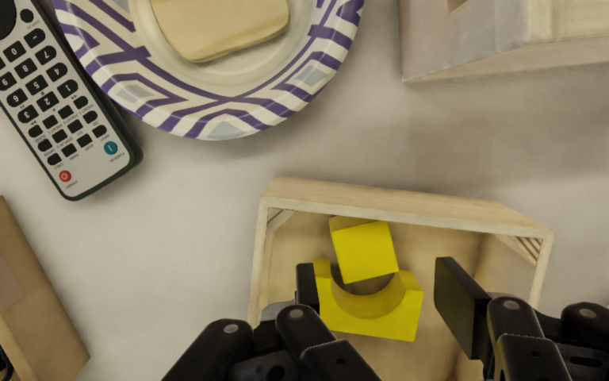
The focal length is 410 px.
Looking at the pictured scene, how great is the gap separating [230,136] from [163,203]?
7.5cm

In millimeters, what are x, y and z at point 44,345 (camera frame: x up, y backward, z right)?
(-90, -238, -150)

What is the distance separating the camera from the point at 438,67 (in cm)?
16.1

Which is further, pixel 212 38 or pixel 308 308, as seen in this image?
pixel 212 38

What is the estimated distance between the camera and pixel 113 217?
9.96 inches

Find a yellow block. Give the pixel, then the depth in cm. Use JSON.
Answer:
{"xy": [342, 312], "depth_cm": 22.1}

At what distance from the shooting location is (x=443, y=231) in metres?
0.242

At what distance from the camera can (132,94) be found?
20.1 centimetres

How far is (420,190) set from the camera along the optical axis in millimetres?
242

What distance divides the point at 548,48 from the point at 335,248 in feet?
0.443

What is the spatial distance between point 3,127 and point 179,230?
12.0cm

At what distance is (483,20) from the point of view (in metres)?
0.115

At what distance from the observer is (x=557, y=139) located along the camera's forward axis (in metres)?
0.234

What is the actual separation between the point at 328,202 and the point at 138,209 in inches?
5.12

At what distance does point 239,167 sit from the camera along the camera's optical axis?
0.244 m

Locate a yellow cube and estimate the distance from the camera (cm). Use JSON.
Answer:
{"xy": [371, 255], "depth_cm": 21.5}

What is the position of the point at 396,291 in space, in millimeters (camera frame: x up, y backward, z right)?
(-57, -232, 52)

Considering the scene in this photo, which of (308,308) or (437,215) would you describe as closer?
(308,308)
